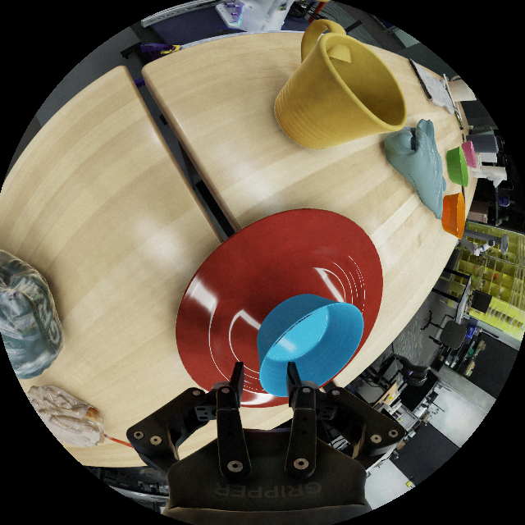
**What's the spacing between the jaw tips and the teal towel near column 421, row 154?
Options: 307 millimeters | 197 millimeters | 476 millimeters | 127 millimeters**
307 millimeters

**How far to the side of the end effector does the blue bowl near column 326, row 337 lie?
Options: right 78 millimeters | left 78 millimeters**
right 78 millimeters

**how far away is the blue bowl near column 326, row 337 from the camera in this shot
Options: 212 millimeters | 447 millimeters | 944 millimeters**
212 millimeters

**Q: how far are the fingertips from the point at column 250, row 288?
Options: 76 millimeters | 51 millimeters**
76 millimeters

